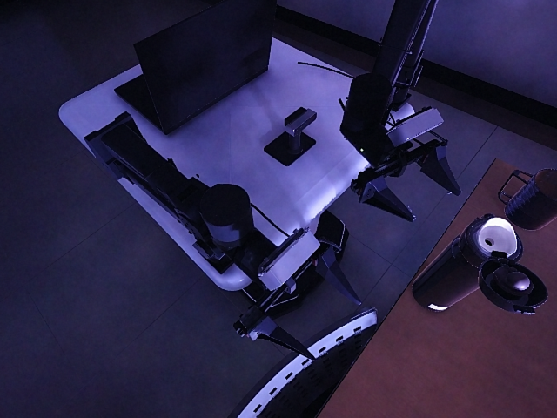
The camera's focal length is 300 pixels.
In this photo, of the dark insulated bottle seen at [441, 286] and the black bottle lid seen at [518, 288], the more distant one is the dark insulated bottle.
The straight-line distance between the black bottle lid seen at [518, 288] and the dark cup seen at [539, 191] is 32.3 cm.
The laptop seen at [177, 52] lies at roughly 61.7 cm from the camera.
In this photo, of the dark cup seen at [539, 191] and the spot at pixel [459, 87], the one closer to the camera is the dark cup seen at [539, 191].
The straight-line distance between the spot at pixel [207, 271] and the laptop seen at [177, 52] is 45.2 cm.
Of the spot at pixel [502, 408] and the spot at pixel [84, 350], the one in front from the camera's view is the spot at pixel [502, 408].
